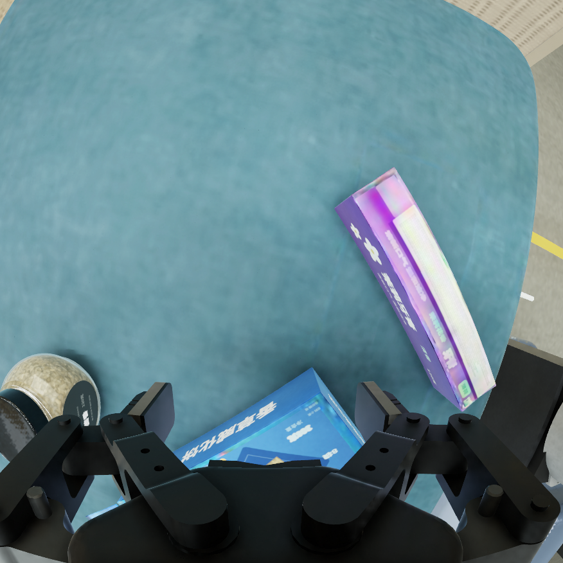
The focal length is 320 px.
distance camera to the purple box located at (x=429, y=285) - 8.2 inches
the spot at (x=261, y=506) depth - 2.4 inches
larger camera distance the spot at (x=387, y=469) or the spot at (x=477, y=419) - the spot at (x=477, y=419)
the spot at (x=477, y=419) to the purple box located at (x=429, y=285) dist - 5.1 inches
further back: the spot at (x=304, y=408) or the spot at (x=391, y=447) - the spot at (x=304, y=408)
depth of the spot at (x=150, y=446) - 2.9 inches
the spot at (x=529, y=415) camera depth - 12.3 inches
